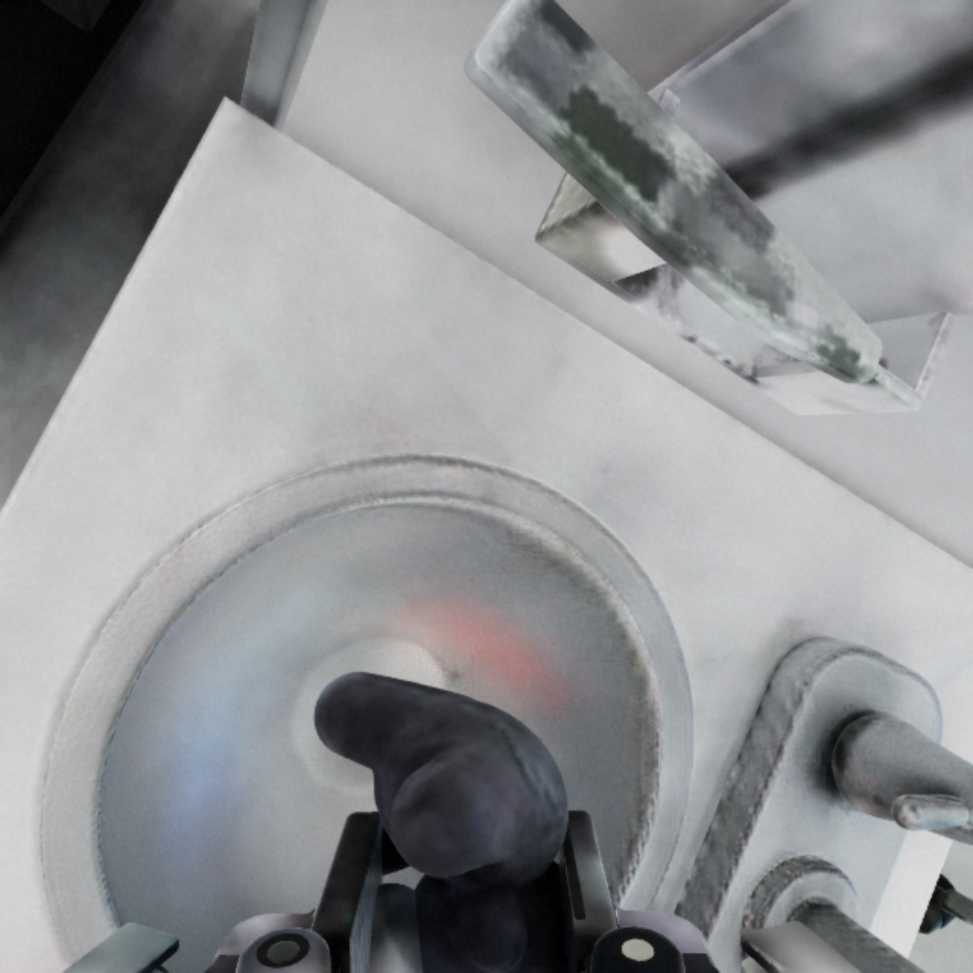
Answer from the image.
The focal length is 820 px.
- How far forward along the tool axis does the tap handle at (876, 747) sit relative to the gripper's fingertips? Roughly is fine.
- approx. 0.07 m
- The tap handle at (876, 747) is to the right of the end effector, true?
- yep
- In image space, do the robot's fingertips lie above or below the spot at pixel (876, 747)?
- below
